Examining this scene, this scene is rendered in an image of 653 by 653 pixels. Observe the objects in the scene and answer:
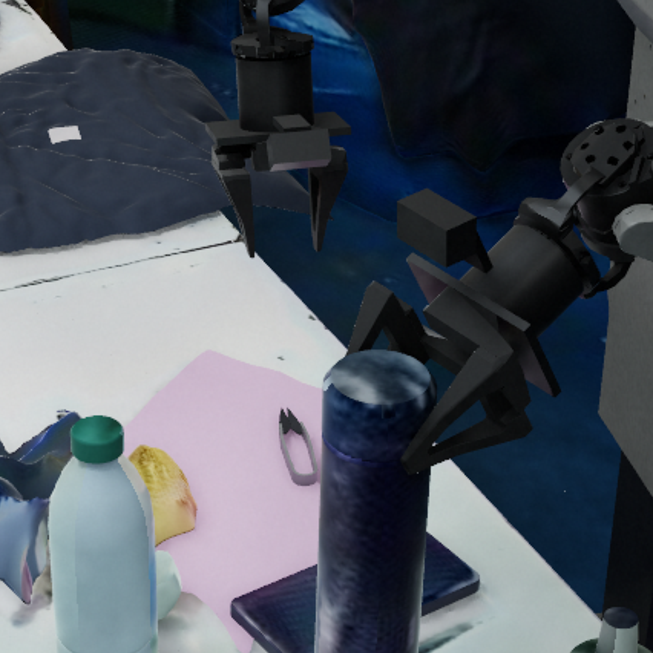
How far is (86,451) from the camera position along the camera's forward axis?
1262 millimetres

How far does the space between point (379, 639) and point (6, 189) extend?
870 mm

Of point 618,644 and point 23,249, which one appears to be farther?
point 23,249

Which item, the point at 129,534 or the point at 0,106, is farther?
the point at 0,106

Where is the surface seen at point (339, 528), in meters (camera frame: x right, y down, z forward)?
(0.008, 0.118, 1.182)

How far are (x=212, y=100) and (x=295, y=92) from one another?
0.751 m

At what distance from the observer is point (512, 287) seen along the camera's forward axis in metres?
1.172

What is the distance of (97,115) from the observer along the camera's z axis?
210.5 cm

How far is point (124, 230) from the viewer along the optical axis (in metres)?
1.916

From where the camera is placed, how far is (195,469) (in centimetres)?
158.8

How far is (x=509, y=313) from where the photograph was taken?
45.25 inches

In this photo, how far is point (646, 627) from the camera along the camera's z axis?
6.190 ft

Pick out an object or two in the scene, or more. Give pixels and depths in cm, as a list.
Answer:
- dark flask [382, 635]: 121.7 cm
- dark grey garment [25, 147]: 202.8 cm
- water bottle [95, 544]: 127.8 cm

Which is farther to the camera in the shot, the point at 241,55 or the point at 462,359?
the point at 241,55

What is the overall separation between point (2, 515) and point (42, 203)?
1.729 feet

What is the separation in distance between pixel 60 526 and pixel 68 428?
1.037 feet

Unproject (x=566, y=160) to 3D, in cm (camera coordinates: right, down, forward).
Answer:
(14.4, -10.0, 121.4)

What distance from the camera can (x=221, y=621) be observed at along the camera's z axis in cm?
143.0
